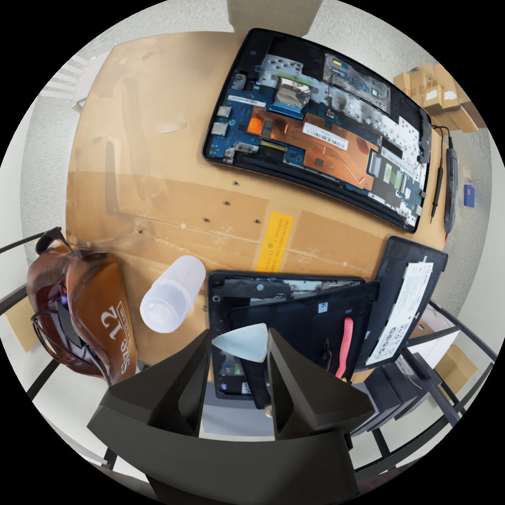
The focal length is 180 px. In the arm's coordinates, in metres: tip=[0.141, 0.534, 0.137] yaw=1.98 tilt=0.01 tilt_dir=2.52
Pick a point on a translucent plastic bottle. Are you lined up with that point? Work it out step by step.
Translucent plastic bottle: at (177, 273)
Where the gripper would land: (242, 269)
Gap right in the picture ≈ -0.059 m
Gap up in the picture ≈ 0.016 m, ignoring height (the point only appears below the landing spot because of the viewpoint)
Picture right, in the arm's axes = (cos(yaw), sin(yaw)) = (cos(1.98), sin(1.98)) = (-0.398, 0.917)
Picture up, in the arm's axes = (-sin(yaw), cos(yaw)) = (-0.917, -0.398)
Move = gap right × picture right + gap up × picture up = -0.059 × (-0.398, 0.917) + 0.016 × (-0.917, -0.398) = (0.009, -0.060) m
New position = tip + move = (0.141, 0.534) + (0.009, -0.060) = (0.150, 0.474) m
Distance to move = √(0.009² + (-0.060)²) = 0.061 m
Lined up (within 0.02 m)? 0.061 ≥ 0.02, so no
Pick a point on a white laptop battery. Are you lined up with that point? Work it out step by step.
White laptop battery: at (414, 279)
Where the gripper would land: (242, 269)
Gap right in the picture ≈ 0.279 m
Gap up in the picture ≈ -0.011 m
Picture right, in the arm's axes = (cos(yaw), sin(yaw)) = (cos(1.98), sin(1.98)) = (-0.398, 0.917)
Picture up, in the arm's axes = (-sin(yaw), cos(yaw)) = (-0.917, -0.398)
Move = gap right × picture right + gap up × picture up = 0.279 × (-0.398, 0.917) + (-0.011) × (-0.917, -0.398) = (-0.101, 0.260) m
New position = tip + move = (0.141, 0.534) + (-0.101, 0.260) = (0.040, 0.794) m
Distance to move = √((-0.101)² + 0.260²) = 0.279 m
Lined up (within 0.02 m)? 0.279 ≥ 0.02, so no
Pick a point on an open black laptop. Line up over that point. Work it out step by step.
Open black laptop: at (274, 96)
Where the gripper would land: (242, 269)
Gap right in the picture ≈ 0.023 m
Gap up in the picture ≈ 0.195 m
Picture right, in the arm's axes = (cos(yaw), sin(yaw)) = (cos(1.98), sin(1.98)) = (-0.398, 0.917)
Picture up, in the arm's axes = (-sin(yaw), cos(yaw)) = (-0.917, -0.398)
Move = gap right × picture right + gap up × picture up = 0.023 × (-0.398, 0.917) + 0.195 × (-0.917, -0.398) = (-0.188, -0.057) m
New position = tip + move = (0.141, 0.534) + (-0.188, -0.057) = (-0.047, 0.477) m
Distance to move = √((-0.188)² + (-0.057)²) = 0.196 m
Lined up already (within 0.02 m)? 0.196 ≥ 0.02, so no
